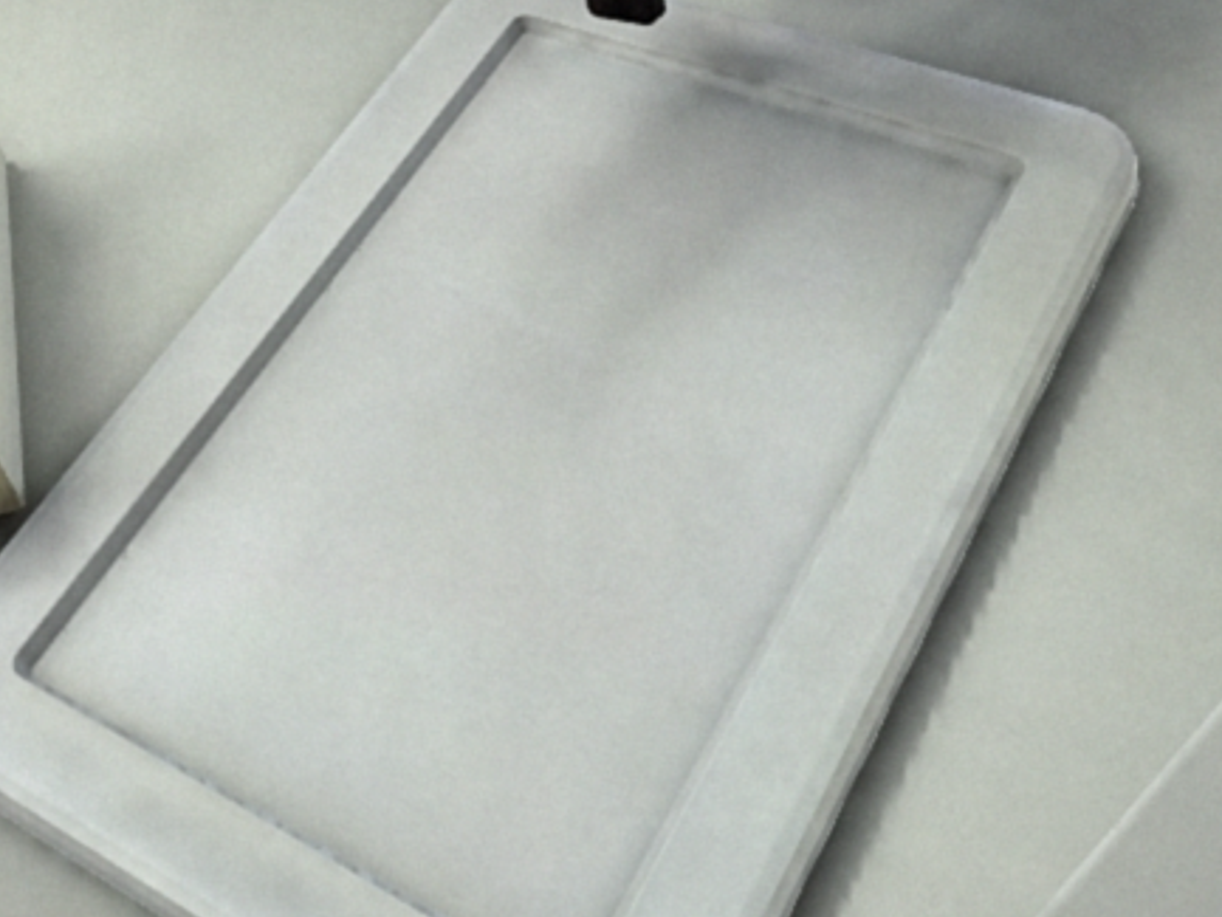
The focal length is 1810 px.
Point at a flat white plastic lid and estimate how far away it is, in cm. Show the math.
Position in the image: (769, 390)
Edges: (182, 330), (902, 678)
Size in the image = sqrt((902 - 182)**2 + (678 - 330)**2) = 800 px
Physical size ~ 19.7 cm
Depth = focal length * physical size / size in the image = 1810 * 19.7 / 800 = 44.6 cm
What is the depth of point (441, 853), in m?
0.374
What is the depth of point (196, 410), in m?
0.457
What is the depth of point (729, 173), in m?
0.482
